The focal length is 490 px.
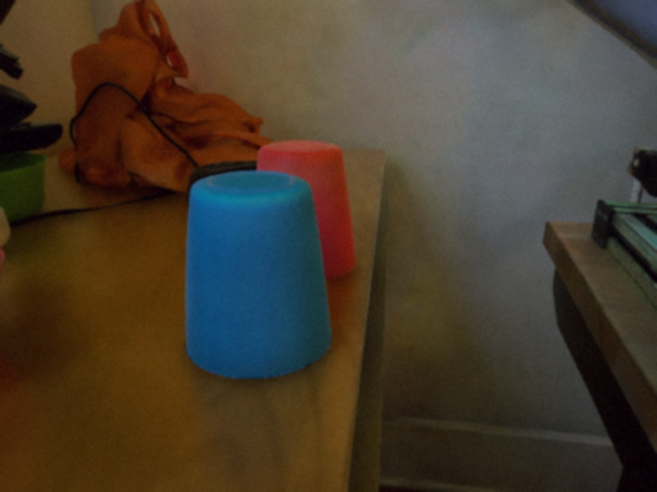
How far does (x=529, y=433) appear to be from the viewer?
101.6cm

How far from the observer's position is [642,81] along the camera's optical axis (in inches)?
30.29

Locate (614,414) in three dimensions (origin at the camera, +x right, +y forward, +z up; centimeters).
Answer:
(21.1, 36.2, -12.5)

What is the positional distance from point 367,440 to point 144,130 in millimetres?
419

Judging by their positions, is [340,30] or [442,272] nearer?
[340,30]

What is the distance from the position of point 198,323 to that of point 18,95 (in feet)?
1.015

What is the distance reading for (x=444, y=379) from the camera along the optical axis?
1.012 meters

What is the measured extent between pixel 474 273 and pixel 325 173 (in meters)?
0.679

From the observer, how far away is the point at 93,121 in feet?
1.801

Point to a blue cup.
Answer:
[245, 265]

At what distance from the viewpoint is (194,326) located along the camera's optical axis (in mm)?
230

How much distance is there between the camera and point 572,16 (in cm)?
75.1

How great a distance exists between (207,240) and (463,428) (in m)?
0.965

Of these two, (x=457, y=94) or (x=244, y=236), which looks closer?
(x=244, y=236)

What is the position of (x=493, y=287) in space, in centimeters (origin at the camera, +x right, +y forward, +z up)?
(31.1, 92.6, -7.9)

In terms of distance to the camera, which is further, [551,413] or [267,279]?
[551,413]

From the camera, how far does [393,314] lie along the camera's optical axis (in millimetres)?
975

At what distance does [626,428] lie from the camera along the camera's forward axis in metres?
0.339
